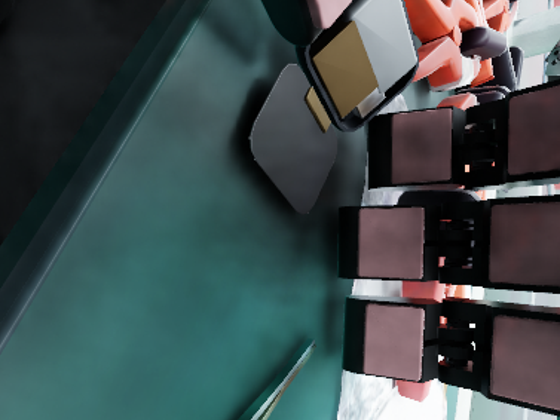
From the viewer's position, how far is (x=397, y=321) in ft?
0.424

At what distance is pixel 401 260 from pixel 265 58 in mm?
78

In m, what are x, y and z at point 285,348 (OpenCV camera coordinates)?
(0.002, 0.045, 0.124)

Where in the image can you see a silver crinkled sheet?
(355, 392)

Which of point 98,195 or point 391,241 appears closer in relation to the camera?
point 98,195

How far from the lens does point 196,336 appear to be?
9.4 cm

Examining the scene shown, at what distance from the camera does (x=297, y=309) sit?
0.432ft

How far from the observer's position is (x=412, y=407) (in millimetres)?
204

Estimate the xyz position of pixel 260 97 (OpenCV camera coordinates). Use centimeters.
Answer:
(-0.6, -3.3, 12.4)

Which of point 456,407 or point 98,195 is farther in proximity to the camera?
point 456,407

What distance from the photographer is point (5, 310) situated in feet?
0.204

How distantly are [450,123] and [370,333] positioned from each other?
0.243 ft

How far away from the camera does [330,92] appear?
133mm

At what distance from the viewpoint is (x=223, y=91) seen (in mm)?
110

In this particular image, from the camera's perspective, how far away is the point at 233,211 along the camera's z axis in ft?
0.359

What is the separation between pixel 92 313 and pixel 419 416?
7.92 inches

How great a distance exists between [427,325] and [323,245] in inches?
1.73

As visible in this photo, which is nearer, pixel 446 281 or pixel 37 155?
pixel 446 281
